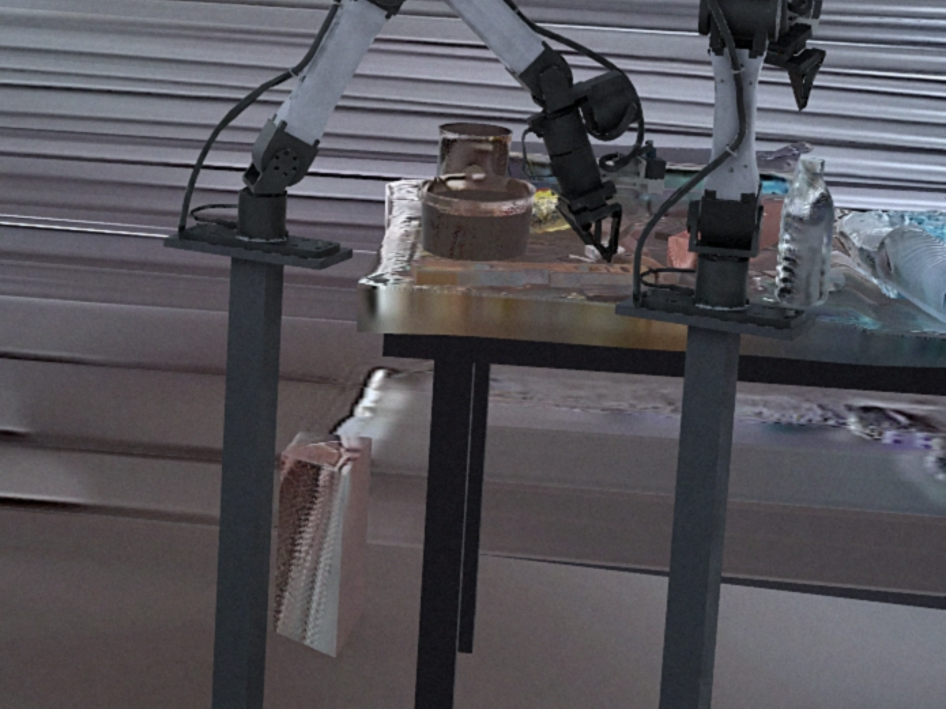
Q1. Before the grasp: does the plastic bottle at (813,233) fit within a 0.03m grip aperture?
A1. no

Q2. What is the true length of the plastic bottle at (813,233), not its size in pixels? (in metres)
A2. It's about 0.16m long.

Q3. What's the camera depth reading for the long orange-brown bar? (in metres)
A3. That's 4.09m.

